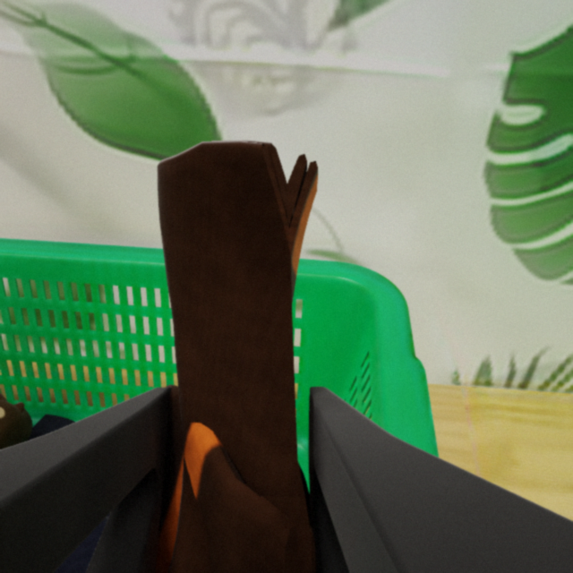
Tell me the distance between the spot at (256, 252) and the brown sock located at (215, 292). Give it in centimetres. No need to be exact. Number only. 1
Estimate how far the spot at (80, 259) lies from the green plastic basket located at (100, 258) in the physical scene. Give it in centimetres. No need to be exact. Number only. 1
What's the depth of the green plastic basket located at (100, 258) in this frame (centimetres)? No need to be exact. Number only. 29
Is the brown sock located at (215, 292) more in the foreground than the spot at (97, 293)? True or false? True.
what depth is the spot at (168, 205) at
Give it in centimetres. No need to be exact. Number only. 8
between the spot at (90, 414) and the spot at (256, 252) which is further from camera spot at (90, 414)
